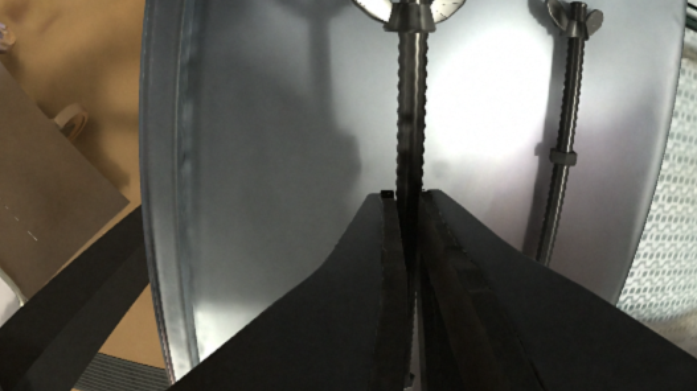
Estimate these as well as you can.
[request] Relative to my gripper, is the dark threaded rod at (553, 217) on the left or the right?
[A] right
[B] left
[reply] [A] right
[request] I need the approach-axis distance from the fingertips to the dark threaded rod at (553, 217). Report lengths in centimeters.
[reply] 2.4 centimeters
